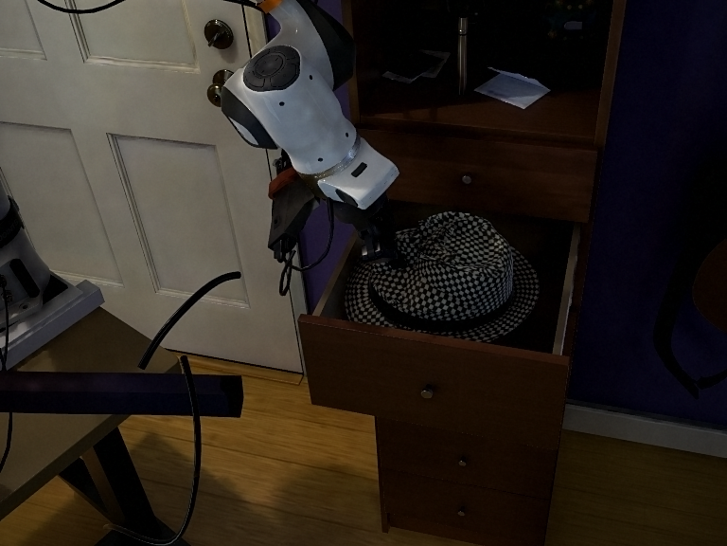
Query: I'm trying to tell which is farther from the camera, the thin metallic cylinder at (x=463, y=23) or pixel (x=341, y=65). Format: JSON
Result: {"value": "thin metallic cylinder at (x=463, y=23)"}
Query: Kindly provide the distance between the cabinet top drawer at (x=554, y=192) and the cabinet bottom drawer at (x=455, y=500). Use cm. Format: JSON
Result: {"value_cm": 84}
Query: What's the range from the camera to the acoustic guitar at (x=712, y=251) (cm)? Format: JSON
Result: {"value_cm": 146}
